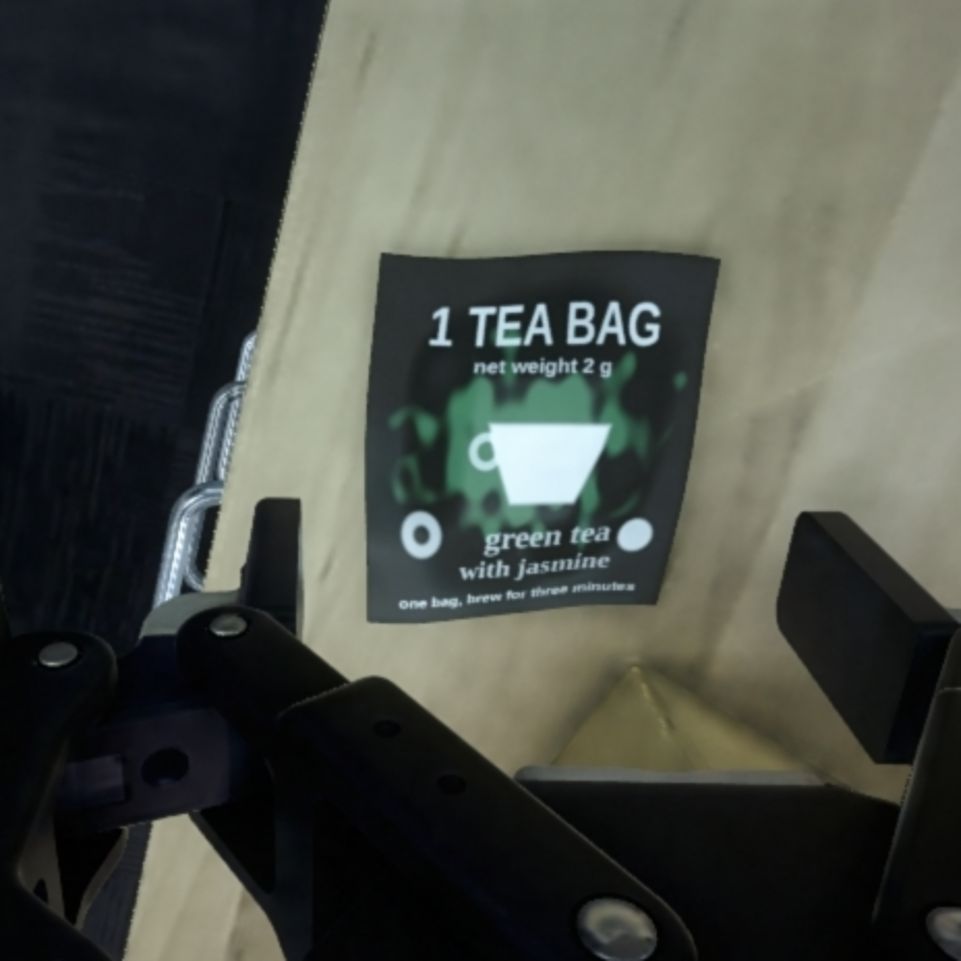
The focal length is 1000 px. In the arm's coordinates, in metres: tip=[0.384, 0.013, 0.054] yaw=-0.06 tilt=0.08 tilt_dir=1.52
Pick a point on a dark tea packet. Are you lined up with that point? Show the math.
Dark tea packet: pixel (570, 361)
Going straight down, the gripper lands at: (510, 480)
Error right in the picture ≈ 0.010 m
Error up in the picture ≈ 0.025 m
Picture right, in the arm's axes = (cos(yaw), sin(yaw)) = (cos(-0.06), sin(-0.06)) = (0.998, -0.060)
Picture up, in the arm's axes = (-sin(yaw), cos(yaw)) = (0.060, 0.998)
Move = error right · picture right + error up · picture up = 0.010 · (0.998, -0.060) + 0.025 · (0.060, 0.998) = (0.011, 0.024) m
Target = tip + move = (0.384, 0.013) + (0.011, 0.024) = (0.395, 0.037) m
Length of the move = √(0.011² + 0.024²) = 0.026 m
Lined up (within 0.02 m)? 0.026 ≥ 0.02, so no
